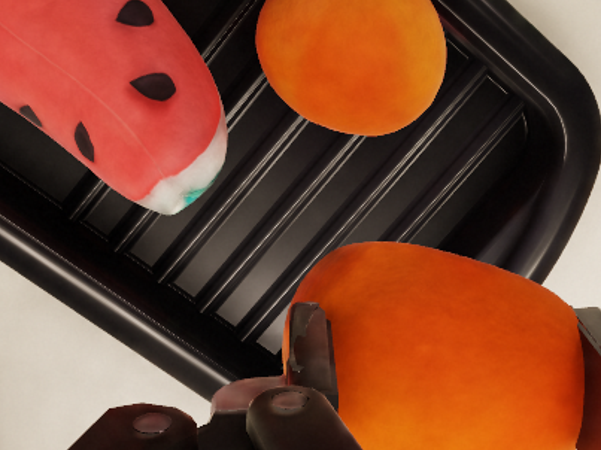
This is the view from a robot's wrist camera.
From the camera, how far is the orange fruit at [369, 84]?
23.8 cm
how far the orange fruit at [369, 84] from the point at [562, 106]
6.5 cm
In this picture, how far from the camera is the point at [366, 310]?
15.5 cm
